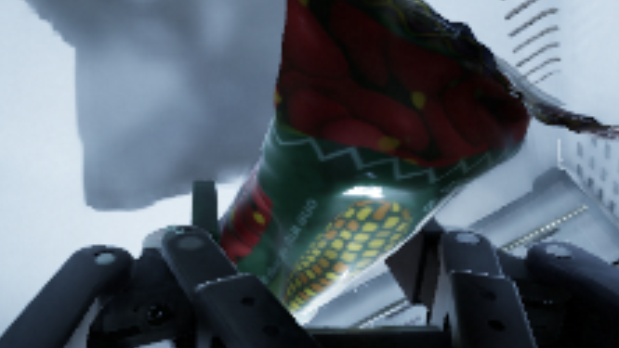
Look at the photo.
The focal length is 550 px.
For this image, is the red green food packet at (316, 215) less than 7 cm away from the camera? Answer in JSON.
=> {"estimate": false}
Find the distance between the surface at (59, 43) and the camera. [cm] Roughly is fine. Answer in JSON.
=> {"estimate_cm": 14}
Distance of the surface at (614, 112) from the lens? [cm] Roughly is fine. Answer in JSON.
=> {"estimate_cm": 29}
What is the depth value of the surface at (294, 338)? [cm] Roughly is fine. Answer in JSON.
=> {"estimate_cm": 9}
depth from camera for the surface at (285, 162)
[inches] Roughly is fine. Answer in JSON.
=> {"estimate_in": 4}
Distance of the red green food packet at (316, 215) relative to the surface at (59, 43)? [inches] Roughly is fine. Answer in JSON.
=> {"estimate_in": 3}
